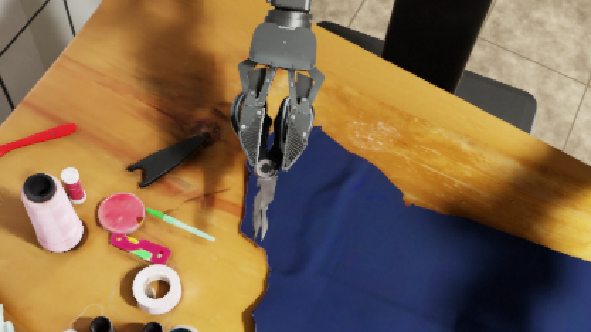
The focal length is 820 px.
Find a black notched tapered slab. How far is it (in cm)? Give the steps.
Position in the image: (166, 159)
Edge pixels: (144, 172), (202, 137)
Apparent size = √((202 - 144)² + (172 - 137)²) = 68 px
Actual size ≈ 8.7 cm
Depth = focal length × actual size / apparent size = 820 × 8.7 / 68 = 104.9 cm
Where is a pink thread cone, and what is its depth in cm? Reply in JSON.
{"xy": [64, 236], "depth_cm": 95.1}
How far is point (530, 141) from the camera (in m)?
1.164
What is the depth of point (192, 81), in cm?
112.4
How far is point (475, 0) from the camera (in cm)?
126.5
